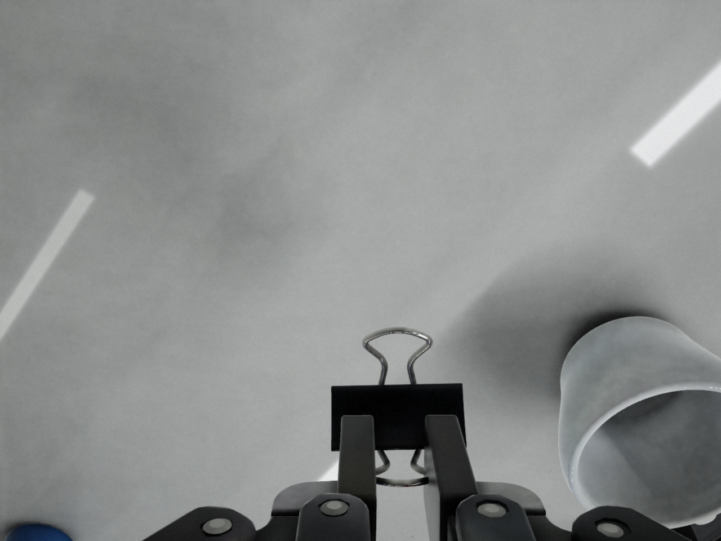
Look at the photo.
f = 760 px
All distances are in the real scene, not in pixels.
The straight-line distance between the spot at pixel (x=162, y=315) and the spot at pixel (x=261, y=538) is 14.2 centimetres.
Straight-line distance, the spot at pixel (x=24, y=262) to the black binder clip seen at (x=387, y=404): 13.4 centimetres.
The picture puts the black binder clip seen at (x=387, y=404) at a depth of 18.6 centimetres.
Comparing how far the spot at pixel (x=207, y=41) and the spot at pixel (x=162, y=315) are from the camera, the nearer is the spot at pixel (x=207, y=41).
